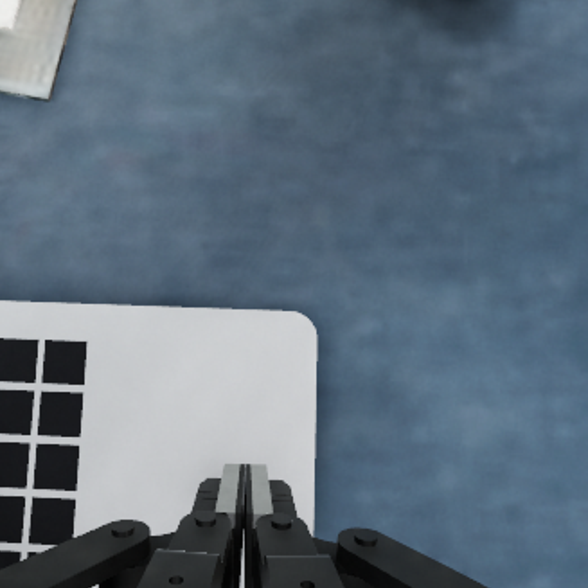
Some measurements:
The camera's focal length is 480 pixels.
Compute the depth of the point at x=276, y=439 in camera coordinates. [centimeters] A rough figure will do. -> 17 centimeters
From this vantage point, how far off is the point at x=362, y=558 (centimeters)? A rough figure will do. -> 9 centimeters
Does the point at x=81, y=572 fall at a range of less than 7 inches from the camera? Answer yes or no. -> Yes
